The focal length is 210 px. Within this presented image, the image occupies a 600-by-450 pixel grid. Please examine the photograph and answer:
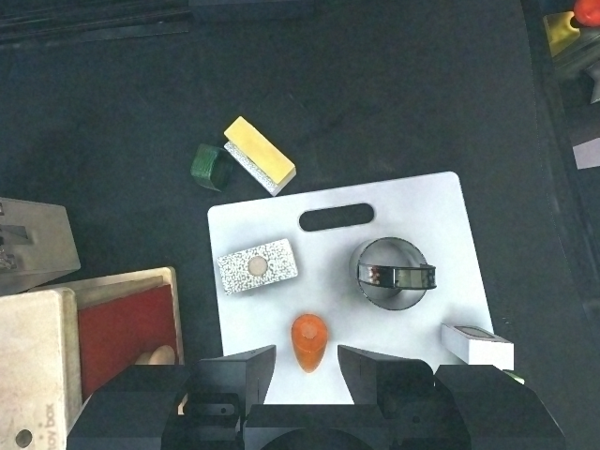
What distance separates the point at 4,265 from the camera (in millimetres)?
151

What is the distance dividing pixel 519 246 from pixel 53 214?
0.49 metres

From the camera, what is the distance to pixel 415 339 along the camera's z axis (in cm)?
21.2

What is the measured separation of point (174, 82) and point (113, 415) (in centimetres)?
30.2

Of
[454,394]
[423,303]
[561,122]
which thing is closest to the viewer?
[454,394]

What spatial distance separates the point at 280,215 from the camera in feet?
0.74

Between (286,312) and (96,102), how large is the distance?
32.6 cm

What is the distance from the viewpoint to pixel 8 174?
0.24m

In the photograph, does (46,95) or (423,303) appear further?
(46,95)

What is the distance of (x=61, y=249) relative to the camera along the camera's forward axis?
21.0cm

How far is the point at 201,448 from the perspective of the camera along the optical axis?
0.285 ft

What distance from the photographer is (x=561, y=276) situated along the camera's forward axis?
222 millimetres

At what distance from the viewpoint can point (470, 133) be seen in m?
0.24

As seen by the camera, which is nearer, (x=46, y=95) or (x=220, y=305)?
(x=220, y=305)

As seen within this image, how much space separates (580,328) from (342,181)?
0.948ft

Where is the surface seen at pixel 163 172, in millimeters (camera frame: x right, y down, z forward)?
(-154, -60, 237)

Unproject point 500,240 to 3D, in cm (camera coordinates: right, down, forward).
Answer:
(21.6, 1.7, 22.6)
